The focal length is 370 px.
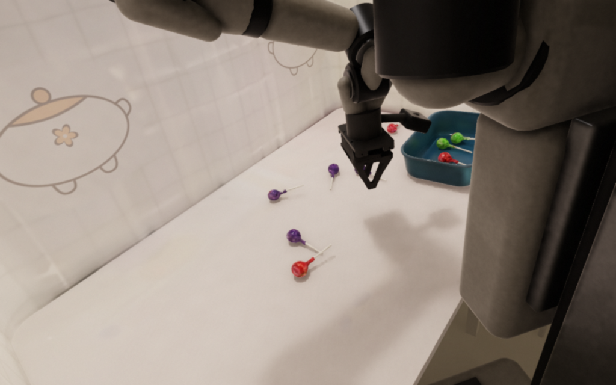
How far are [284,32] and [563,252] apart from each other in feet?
1.190

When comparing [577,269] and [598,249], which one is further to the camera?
[577,269]

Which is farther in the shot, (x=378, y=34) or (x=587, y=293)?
(x=587, y=293)

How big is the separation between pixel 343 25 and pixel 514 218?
0.943 ft

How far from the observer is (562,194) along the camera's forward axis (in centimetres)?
31.3

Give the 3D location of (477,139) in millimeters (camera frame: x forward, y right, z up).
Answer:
(366, 169, 53)

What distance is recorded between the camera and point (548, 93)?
0.274 meters

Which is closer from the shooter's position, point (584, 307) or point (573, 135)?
point (573, 135)

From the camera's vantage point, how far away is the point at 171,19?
0.332 meters

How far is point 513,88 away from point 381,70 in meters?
0.107

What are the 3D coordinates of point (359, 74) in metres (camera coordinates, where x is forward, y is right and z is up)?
(0.500, 0.070, 0.160)

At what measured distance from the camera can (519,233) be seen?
351 millimetres

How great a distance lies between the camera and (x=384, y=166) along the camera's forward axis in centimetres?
61.3

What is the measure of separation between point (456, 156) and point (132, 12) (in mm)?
731

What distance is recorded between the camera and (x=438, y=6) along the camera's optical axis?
21.8 centimetres

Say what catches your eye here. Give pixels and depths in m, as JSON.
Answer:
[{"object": "red lollipop", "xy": [299, 269], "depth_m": 0.608}]

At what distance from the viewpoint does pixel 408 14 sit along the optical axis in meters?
0.228

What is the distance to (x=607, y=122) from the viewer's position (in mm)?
271
